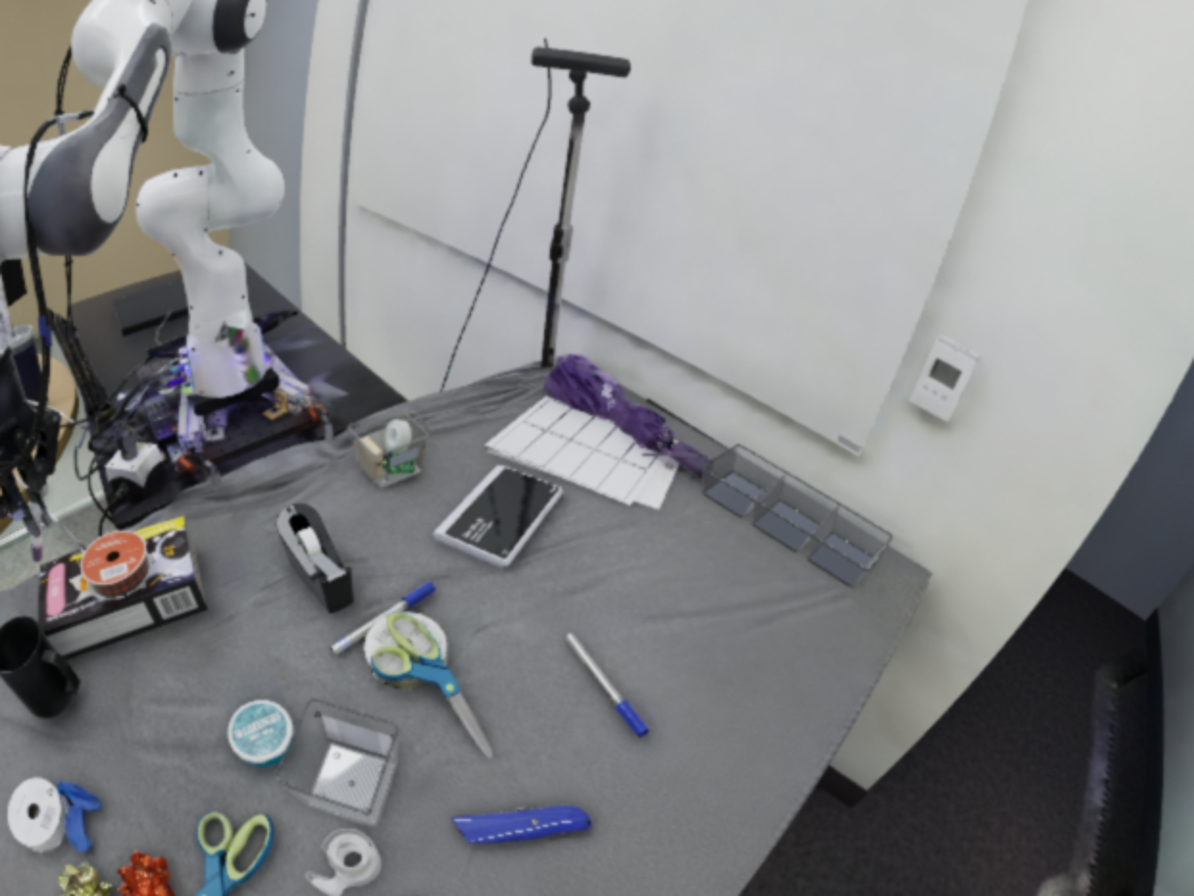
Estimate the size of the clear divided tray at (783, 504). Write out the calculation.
Physical size ≈ 33.8 cm
Edge pixels: (709, 463), (875, 563)
Apparent size = √((875 − 709)² + (563 − 463)²) = 194 px
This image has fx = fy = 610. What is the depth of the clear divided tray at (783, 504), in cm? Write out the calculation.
Depth = focal length × physical size / apparent size = 610 × 33.8 / 194 = 106.3 cm
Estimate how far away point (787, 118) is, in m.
0.848
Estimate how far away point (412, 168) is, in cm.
146.9
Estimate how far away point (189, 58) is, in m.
0.480
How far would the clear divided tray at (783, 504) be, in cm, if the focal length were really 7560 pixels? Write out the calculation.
Depth = focal length × physical size / apparent size = 7560 × 33.8 / 194 = 1317.2 cm
